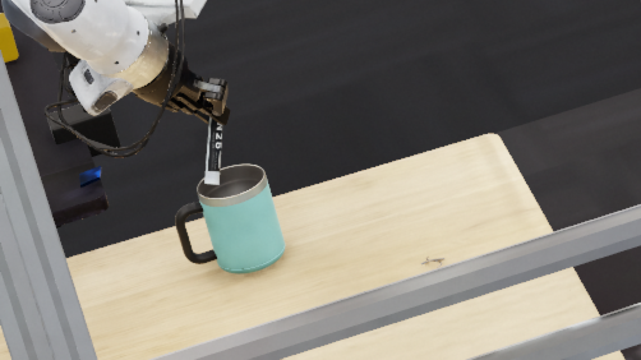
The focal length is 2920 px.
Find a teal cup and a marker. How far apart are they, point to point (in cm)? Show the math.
Teal cup: at (243, 225), depth ≈ 365.3 cm
Marker: at (217, 137), depth ≈ 364.3 cm
Offset across the image ≈ 11.5 cm
Depth offset = 365.3 - 364.3 = 1.0 cm
Distance = √(offset across the image² + depth offset²) = √(11.5² + 1.0²) = 11.5 cm
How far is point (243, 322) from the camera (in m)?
3.578
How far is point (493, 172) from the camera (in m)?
3.788
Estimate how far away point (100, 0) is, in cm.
338.0
